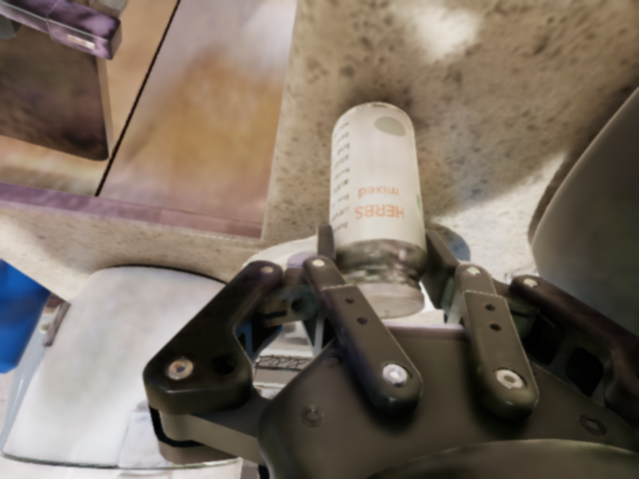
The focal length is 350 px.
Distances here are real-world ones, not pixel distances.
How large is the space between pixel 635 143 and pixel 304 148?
0.563 ft

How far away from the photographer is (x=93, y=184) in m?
0.384

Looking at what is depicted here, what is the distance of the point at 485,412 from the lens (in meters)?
0.076

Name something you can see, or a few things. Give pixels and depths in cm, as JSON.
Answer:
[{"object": "spice shaker", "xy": [368, 205], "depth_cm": 15.2}]

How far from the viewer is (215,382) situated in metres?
0.076

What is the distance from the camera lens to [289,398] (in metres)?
0.076

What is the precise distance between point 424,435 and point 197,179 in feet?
1.311

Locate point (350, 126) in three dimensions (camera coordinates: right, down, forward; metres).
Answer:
(0.016, -0.058, 0.178)

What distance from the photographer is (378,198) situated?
0.500 feet

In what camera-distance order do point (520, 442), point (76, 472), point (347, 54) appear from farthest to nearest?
point (76, 472) → point (347, 54) → point (520, 442)

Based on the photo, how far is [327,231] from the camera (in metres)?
0.159

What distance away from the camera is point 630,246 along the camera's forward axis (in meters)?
0.163

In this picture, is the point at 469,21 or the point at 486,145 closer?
the point at 469,21

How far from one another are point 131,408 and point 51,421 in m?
0.074

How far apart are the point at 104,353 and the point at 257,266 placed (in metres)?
0.332

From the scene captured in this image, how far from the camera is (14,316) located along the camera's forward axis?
56.9cm

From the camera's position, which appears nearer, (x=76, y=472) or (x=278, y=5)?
(x=76, y=472)

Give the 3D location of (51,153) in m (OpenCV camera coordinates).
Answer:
(-0.301, -0.097, 0.389)
